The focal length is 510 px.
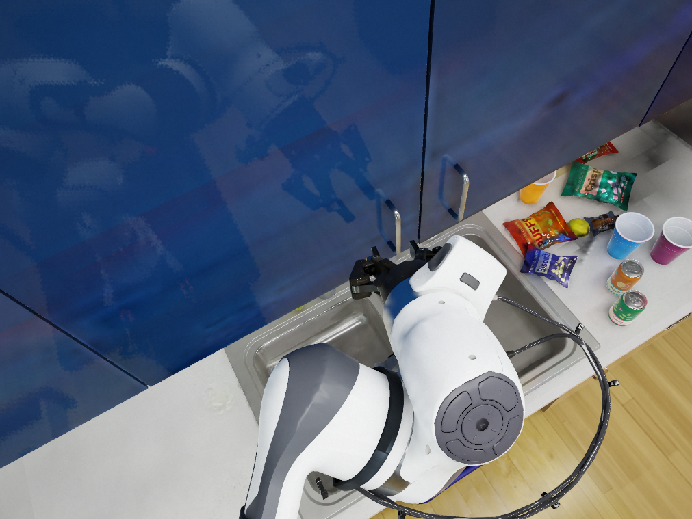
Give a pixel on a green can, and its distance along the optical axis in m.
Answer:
(625, 303), 1.208 m

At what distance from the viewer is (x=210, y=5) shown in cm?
35.6

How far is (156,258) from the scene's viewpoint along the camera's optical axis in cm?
52.8

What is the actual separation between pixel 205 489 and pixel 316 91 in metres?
1.047

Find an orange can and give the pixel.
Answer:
(629,276)

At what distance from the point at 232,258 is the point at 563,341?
1.013 meters

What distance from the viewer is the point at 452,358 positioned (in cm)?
37.4

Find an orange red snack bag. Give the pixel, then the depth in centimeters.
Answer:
(528, 231), 141.4 centimeters

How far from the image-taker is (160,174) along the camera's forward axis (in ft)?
1.466

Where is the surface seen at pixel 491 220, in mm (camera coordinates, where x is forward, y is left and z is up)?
(1483, -426, 114)

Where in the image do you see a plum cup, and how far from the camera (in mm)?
[676, 232], 1330 mm

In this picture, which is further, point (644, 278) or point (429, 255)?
point (644, 278)

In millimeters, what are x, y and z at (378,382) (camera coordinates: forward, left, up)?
(426, -27, -103)

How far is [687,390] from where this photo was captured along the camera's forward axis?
2016 millimetres

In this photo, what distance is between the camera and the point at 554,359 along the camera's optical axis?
1268 millimetres

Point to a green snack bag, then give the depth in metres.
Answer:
(597, 190), 1.441 metres

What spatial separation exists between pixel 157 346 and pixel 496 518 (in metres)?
0.444

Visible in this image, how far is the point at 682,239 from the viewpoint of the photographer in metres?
1.328

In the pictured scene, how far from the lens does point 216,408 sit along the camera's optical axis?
4.208 feet

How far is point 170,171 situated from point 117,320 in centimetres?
21.6

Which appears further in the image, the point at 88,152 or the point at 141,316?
the point at 141,316

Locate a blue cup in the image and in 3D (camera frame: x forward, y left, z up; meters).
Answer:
[628, 232], at (1.368, -0.761, 0.072)

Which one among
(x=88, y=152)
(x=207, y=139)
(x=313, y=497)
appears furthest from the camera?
(x=313, y=497)
